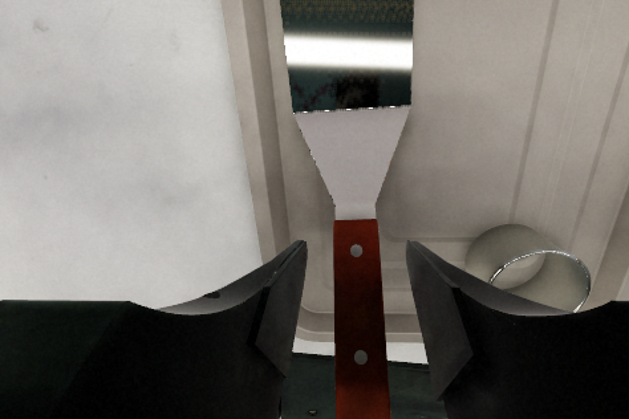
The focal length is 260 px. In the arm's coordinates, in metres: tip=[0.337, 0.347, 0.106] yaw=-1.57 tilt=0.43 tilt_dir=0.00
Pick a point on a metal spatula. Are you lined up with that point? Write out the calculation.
Metal spatula: at (350, 55)
Going straight down, the gripper lands at: (354, 208)
Offset right in the picture ~ -0.001 m
Offset up in the picture ~ 0.096 m
Picture right, in the arm's axes = (cos(yaw), sin(yaw)) = (cos(-1.57), sin(-1.57)) = (0.001, -1.000)
Picture up, in the arm's axes = (-sin(yaw), cos(yaw)) = (1.000, 0.001)
Move = offset right * picture right + offset up * picture up = -0.001 * (0.001, -1.000) + 0.096 * (1.000, 0.001) = (0.096, 0.001) m
New position = tip + move = (0.337, 0.347) + (0.096, 0.001) = (0.433, 0.348) m
Distance to move = sqrt(0.096**2 + 0.001**2) = 0.096 m
Lined up (within 0.02 m)? 0.096 >= 0.02, so no
